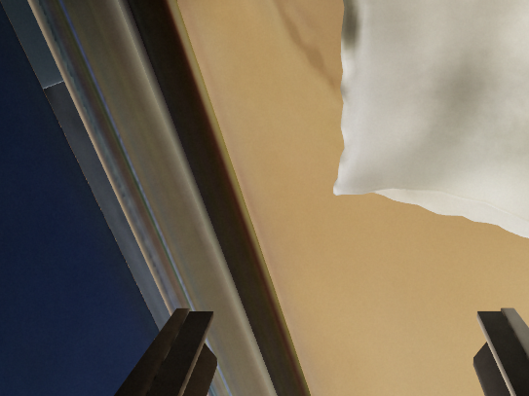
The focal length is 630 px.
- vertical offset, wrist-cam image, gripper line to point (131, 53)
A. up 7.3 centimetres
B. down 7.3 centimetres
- A. up 7.3 centimetres
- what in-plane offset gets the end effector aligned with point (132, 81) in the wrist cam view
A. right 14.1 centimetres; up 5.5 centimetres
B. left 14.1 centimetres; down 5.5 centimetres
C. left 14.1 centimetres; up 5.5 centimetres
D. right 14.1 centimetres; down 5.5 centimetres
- C. left 14.1 centimetres; up 5.5 centimetres
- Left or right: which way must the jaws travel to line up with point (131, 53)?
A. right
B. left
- B. left
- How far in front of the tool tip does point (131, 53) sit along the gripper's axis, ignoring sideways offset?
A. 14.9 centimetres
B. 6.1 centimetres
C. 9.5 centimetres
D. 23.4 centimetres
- D. 23.4 centimetres
